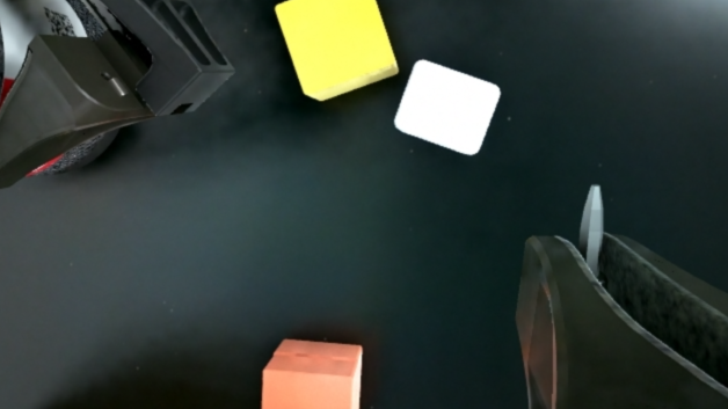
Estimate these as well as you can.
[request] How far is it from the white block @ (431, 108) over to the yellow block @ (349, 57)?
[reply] 3.5 centimeters
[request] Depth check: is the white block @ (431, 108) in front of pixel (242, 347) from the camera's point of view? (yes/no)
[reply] yes
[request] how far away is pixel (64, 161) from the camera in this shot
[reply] 24.1 centimeters
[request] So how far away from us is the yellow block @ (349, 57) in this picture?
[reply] 21.6 centimeters
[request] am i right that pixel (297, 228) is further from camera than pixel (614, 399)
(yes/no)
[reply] yes
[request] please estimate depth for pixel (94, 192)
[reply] 26.3 centimeters
